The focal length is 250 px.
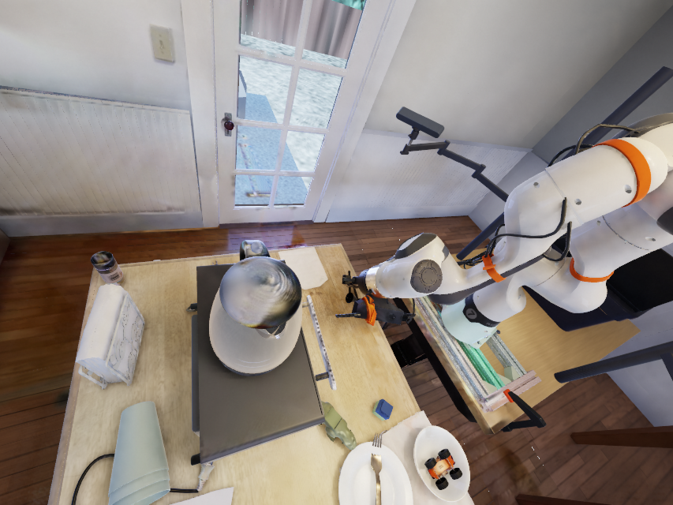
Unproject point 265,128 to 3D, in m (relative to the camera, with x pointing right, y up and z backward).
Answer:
(-0.453, 0.765, -1.536)

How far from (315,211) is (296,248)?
4.636 feet

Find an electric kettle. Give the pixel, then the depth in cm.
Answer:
[260, 282], 33.8 cm

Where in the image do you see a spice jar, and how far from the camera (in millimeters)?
(103,266), 571 millimeters

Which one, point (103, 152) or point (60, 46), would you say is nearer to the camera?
point (60, 46)

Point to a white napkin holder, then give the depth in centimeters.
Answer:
(117,309), 47.5 centimeters

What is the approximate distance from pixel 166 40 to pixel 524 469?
9.734 ft

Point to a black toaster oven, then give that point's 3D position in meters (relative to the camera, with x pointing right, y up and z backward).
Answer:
(233, 418), at (-0.171, -0.271, -0.401)

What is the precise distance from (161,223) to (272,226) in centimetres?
83.5

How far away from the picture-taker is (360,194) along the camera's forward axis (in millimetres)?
2336

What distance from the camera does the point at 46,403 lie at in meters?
1.05

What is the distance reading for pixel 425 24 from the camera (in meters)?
1.43

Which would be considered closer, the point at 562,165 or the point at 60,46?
the point at 562,165

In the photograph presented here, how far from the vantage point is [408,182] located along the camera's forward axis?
245.1cm

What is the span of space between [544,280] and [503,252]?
0.23m

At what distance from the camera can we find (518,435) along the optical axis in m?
1.77

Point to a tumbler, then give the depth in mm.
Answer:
(136, 420), 456 mm

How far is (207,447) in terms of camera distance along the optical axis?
0.37m

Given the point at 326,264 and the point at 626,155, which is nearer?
the point at 626,155

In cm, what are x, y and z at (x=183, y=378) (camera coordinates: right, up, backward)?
(-36.9, -29.9, -57.4)

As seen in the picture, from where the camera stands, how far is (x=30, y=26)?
0.87 metres

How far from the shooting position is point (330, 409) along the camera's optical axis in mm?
594
